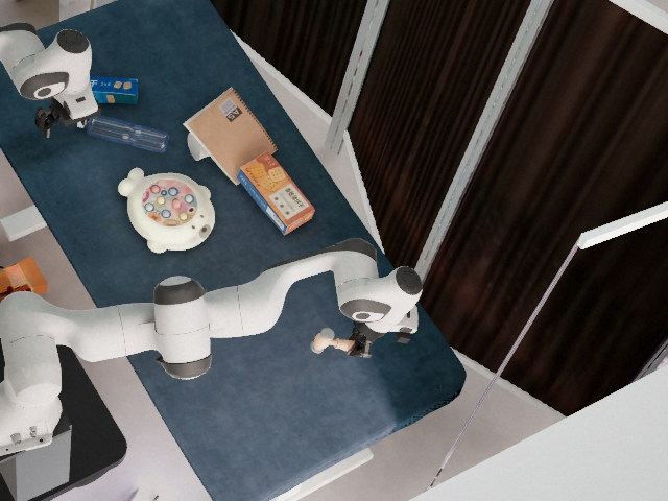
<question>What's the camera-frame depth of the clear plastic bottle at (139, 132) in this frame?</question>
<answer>Roughly 3.90 m.</answer>
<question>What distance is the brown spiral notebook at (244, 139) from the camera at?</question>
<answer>Roughly 3.95 m.</answer>
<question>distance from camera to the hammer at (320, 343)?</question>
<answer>Roughly 3.55 m.</answer>
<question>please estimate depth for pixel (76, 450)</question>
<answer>Roughly 4.10 m.</answer>
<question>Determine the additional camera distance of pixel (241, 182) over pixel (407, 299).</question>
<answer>Roughly 0.61 m.</answer>
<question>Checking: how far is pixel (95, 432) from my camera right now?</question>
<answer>Roughly 4.14 m.</answer>
